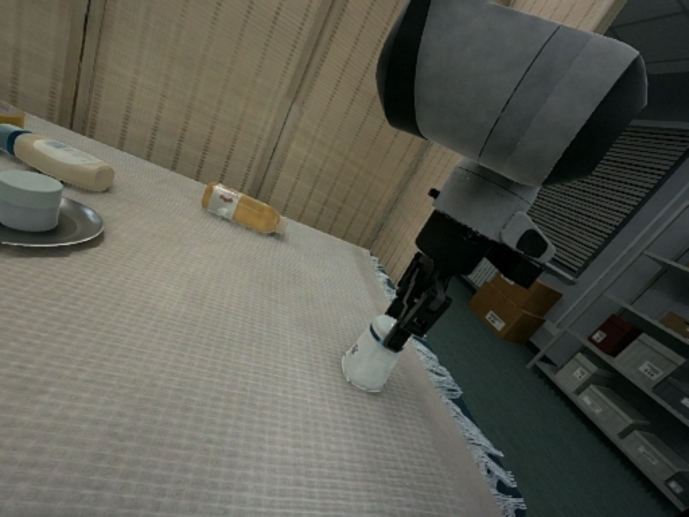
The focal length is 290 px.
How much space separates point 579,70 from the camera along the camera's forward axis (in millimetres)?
164

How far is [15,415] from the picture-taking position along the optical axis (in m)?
0.198

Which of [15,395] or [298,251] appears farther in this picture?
[298,251]

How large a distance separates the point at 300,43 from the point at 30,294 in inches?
31.08

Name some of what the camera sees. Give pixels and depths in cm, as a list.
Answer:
- amber juice bottle (217, 197): 59.1 cm
- silver metal plate (70, 229): 37.2 cm
- mayonnaise bottle (28, 144): 43.3 cm
- white container (377, 362): 36.4 cm

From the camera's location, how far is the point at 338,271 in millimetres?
664

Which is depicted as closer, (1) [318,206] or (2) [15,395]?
(2) [15,395]

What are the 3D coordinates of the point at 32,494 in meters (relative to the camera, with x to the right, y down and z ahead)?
(-0.187, 0.142, 0.172)

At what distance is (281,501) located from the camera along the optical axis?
0.227 metres

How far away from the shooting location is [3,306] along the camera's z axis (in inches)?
10.04

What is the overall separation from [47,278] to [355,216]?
0.903m

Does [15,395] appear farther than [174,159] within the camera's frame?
No

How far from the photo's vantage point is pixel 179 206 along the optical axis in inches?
22.47

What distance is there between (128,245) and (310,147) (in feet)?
2.070

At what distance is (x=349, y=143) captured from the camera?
0.943 metres

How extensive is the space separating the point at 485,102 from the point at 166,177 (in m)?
0.701

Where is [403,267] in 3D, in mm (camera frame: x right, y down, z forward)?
(177, 26, 865)

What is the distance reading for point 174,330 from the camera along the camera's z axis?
0.317 meters
